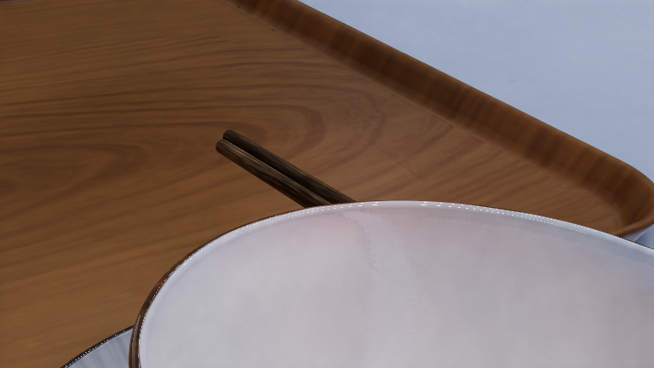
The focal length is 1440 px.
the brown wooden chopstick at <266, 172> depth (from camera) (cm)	36.5
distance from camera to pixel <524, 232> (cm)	27.3
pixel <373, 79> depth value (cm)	52.1
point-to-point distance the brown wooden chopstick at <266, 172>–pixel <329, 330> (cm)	10.1
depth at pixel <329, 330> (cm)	27.0
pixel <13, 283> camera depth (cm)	36.1
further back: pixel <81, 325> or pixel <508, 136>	pixel <508, 136>
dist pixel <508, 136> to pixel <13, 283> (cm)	18.9
